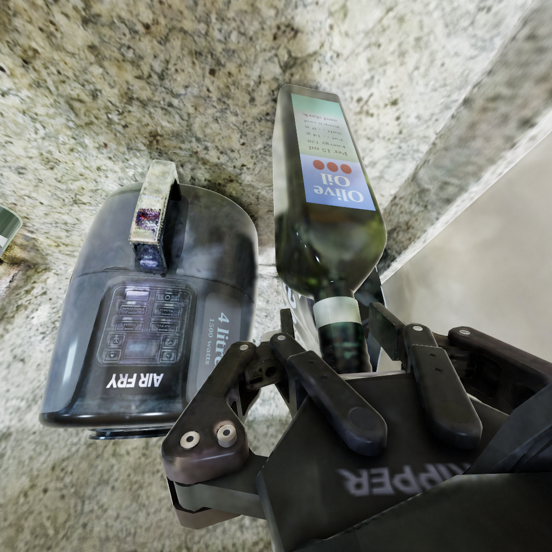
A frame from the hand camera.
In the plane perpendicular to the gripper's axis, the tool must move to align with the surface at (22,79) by thirty-one centimetres left and twenty-one centimetres up.
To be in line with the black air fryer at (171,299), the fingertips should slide sixteen centimetres left.
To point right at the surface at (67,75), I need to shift twenty-six centimetres left and twenty-one centimetres up.
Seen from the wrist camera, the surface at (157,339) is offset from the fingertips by seventeen centimetres left.
